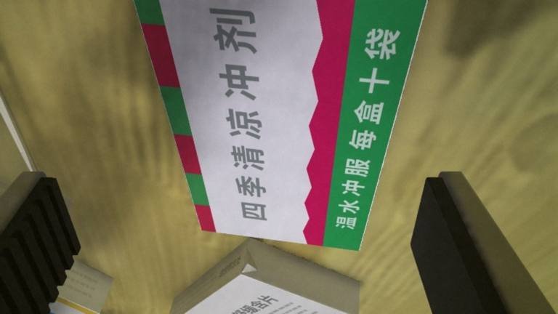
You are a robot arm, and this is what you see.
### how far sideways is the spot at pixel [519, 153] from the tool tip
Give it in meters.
0.094 m to the right or so.

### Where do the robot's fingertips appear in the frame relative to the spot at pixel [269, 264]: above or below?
In the frame, the robot's fingertips are above the spot at pixel [269, 264].

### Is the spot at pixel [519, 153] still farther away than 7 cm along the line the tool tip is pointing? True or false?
false

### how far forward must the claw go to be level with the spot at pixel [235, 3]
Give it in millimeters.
Approx. 25 mm.

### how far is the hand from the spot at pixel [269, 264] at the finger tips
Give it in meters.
About 0.142 m.

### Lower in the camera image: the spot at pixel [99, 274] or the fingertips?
The spot at pixel [99, 274] is lower in the camera image.

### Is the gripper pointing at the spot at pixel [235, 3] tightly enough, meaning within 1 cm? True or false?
false

